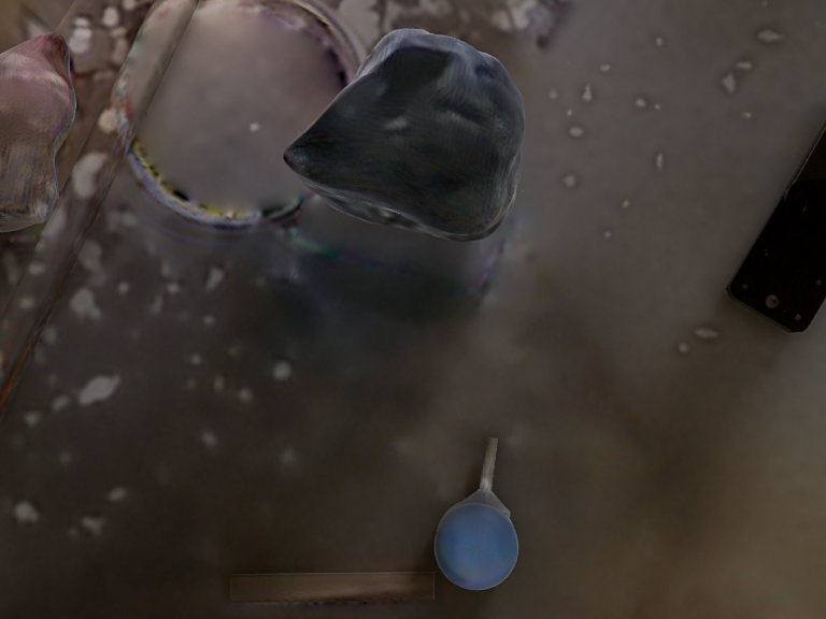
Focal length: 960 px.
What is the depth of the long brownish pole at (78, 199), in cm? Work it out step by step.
Real size ≈ 3.5 cm
Edge pixels: (61, 191), (99, 209)
Apparent size = √((99 − 61)² + (209 − 191)²) = 42 px
Distance = focal length × real size / apparent size = 960 × 3.5 / 42 = 80.0 cm
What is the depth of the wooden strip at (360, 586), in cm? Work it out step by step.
Real size ≈ 16.7 cm
Edge pixels: (230, 588), (434, 586)
Apparent size = √((434 − 230)² + (588 − 586)²) = 204 px
Distance = focal length × real size / apparent size = 960 × 16.7 / 204 = 78.6 cm
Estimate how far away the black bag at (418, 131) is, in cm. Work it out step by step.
Real size ≈ 13.6 cm
Edge pixels: (325, 108), (521, 157)
Apparent size = √((521 − 325)² + (157 − 108)²) = 202 px
Distance = focal length × real size / apparent size = 960 × 13.6 / 202 = 64.6 cm
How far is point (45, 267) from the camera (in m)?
0.802
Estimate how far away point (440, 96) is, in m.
0.590
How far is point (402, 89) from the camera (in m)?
0.591
